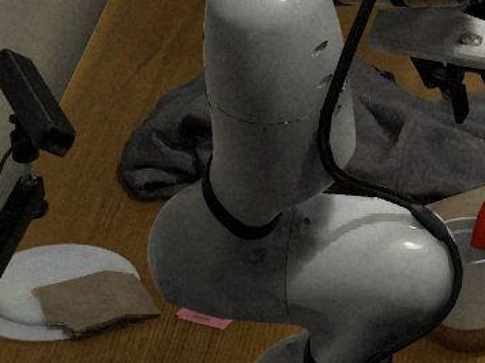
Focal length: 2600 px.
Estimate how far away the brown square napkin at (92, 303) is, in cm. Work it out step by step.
Actual size ≈ 11.7 cm
Endpoints: (45, 315), (148, 290)
Size in the image = √((148 − 45)² + (315 − 290)²) = 106 px
Depth = focal length × actual size / size in the image = 2600 × 11.7 / 106 = 287.0 cm
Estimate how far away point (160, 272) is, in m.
2.106
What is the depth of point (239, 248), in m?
2.056
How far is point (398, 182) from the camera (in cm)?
295.0
